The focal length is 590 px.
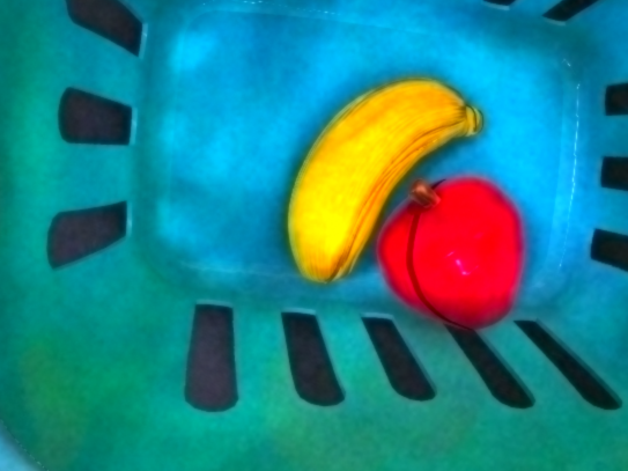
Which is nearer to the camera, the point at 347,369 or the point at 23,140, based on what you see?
the point at 23,140

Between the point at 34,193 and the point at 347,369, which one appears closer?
the point at 34,193

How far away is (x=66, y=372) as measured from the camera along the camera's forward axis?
127mm

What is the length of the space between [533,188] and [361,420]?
138 millimetres

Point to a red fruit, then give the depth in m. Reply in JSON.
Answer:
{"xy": [478, 242], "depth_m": 0.181}

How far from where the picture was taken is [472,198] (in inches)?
7.48

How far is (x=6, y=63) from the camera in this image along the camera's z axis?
0.100 m

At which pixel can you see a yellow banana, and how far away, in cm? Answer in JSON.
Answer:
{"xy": [322, 210], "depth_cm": 19.4}

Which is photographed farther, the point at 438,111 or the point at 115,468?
the point at 438,111

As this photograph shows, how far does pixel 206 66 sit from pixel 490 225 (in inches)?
4.58

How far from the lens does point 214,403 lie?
23.1cm

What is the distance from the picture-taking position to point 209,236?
0.717 ft

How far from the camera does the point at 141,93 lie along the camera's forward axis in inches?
7.72

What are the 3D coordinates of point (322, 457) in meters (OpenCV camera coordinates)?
(0.003, 0.053, 0.134)

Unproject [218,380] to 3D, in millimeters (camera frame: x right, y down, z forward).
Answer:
(-38, 59, 230)

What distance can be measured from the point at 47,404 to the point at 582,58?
0.777 ft

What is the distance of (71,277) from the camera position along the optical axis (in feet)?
0.475

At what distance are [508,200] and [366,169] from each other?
50 mm

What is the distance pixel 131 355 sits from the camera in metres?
0.156
